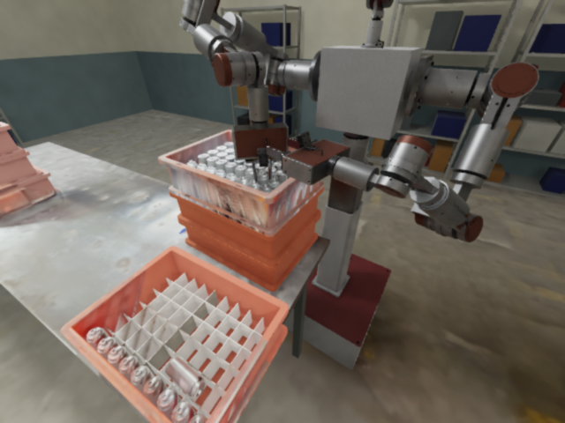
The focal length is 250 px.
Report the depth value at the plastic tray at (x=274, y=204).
0.644m.
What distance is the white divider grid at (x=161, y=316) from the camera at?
0.676m.
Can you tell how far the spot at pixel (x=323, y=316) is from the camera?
1.319m.
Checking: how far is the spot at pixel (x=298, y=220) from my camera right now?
0.818m.
